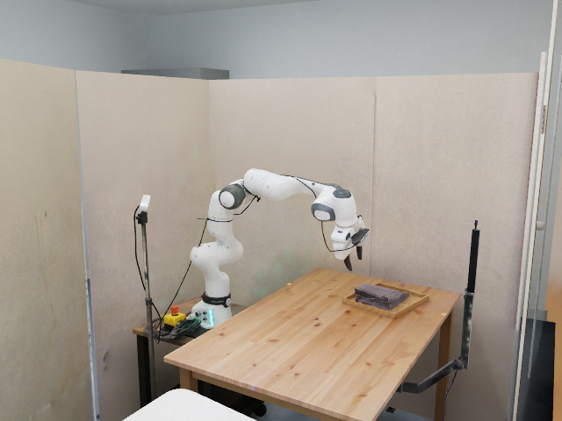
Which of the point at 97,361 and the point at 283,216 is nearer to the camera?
the point at 97,361

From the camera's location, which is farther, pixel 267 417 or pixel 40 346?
pixel 267 417

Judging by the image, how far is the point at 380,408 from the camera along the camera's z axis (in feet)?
4.894

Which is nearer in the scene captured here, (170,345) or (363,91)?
(363,91)

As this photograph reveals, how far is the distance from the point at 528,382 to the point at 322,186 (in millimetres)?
1913

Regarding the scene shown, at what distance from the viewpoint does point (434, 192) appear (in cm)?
245.1

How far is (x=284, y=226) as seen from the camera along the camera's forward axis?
112.30 inches

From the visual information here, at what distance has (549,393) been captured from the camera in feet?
9.693

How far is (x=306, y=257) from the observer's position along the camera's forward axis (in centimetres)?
283.1

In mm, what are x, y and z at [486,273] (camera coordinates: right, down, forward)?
(936, 285, 2387)

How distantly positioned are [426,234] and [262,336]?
1.004 m

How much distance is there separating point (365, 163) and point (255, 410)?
1.393 m

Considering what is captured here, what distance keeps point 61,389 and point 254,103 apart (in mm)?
1641

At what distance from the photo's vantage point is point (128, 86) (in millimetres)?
2394

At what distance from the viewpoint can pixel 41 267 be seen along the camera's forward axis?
1898mm

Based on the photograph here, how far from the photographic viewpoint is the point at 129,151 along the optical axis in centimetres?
243.7

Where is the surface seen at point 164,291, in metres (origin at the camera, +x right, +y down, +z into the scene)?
(-0.607, 0.424, 2.740)

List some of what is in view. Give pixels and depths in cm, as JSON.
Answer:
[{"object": "towel", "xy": [394, 299], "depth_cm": 221.0}, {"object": "wooden tray wall", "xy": [352, 302], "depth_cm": 223.9}, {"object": "emergency stop button", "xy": [169, 321], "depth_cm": 236.4}]
